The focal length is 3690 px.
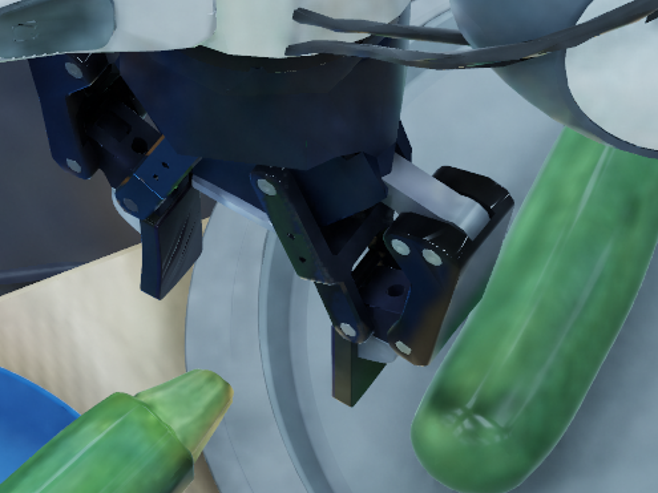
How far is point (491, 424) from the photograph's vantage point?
3.537ft

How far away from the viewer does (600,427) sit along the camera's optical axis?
3.707 feet

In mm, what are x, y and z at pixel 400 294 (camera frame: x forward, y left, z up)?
(1006, -20, -13)

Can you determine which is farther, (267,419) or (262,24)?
(267,419)

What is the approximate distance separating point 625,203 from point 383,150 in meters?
0.19

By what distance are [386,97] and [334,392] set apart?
129 mm

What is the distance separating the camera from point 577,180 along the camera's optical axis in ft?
3.71

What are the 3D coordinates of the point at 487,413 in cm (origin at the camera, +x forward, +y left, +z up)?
(107.9, -4.6, -4.9)

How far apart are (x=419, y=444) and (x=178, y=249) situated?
98 mm

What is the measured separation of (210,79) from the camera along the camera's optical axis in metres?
0.91

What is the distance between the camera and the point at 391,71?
0.93m

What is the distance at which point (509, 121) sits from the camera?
1.20 meters

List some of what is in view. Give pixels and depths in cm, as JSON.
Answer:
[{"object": "large green vegetable", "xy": [564, 231], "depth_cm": 111.8}]

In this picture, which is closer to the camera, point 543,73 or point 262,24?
point 543,73

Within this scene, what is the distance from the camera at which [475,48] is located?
0.79 meters

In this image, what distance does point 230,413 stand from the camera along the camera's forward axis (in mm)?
1117

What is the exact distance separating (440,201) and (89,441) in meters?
0.16
